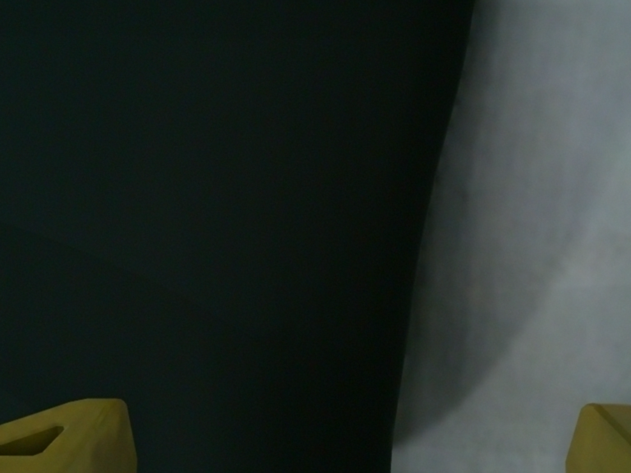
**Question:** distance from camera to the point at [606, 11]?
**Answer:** ~0.097 meters

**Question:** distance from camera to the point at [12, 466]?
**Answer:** ~0.062 meters

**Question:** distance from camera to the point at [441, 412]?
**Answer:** ~0.132 meters

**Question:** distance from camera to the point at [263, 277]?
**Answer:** ~0.105 meters

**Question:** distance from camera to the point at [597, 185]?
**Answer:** ~0.105 meters

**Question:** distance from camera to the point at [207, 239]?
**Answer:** ~0.114 meters

